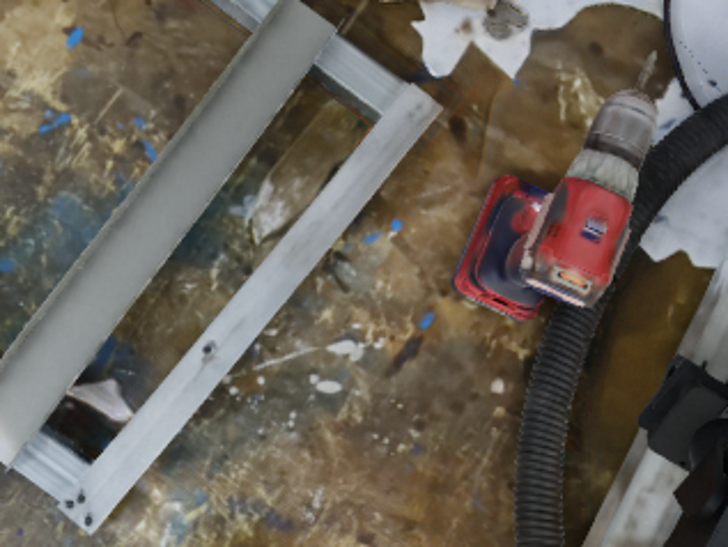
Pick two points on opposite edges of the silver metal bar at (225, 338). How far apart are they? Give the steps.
Real size ≈ 45.1 cm
Endpoints: (74, 521), (429, 95)
Size in pixels = √((429 - 74)² + (521 - 95)²) = 555 px
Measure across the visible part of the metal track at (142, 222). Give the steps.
Real size ≈ 5.8 cm
Endpoints: (119, 205), (175, 248)
Size in pixels = √((175 - 119)² + (248 - 205)²) = 71 px
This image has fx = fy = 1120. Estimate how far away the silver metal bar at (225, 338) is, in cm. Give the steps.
Depth = focal length · real size / size in pixels = 1120 · 45.1 / 555 = 91.0 cm
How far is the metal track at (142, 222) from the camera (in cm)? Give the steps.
Depth = focal length · real size / size in pixels = 1120 · 5.8 / 71 = 91.5 cm
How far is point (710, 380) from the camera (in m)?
0.85
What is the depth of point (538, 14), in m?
1.04
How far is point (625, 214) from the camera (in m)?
0.78
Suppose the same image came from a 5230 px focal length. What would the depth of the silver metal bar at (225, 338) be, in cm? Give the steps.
Depth = focal length · real size / size in pixels = 5230 · 45.1 / 555 = 425.0 cm
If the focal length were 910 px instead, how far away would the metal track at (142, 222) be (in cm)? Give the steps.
Depth = focal length · real size / size in pixels = 910 · 5.8 / 71 = 74.3 cm
